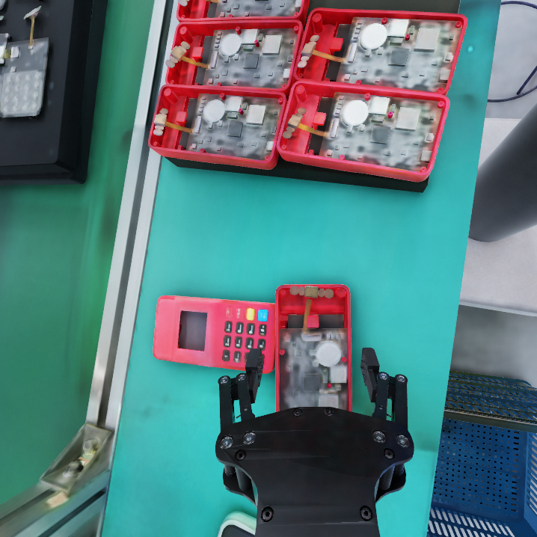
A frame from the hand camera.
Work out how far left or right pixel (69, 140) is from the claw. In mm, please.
left: 258 mm
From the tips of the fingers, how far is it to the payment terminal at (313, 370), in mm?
38 mm
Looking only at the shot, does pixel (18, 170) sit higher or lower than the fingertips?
higher
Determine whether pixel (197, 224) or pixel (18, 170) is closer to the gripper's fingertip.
pixel (197, 224)
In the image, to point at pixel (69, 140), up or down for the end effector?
up
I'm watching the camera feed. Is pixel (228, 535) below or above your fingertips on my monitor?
below
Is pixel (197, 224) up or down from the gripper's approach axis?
up
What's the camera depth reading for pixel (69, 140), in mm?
279 mm
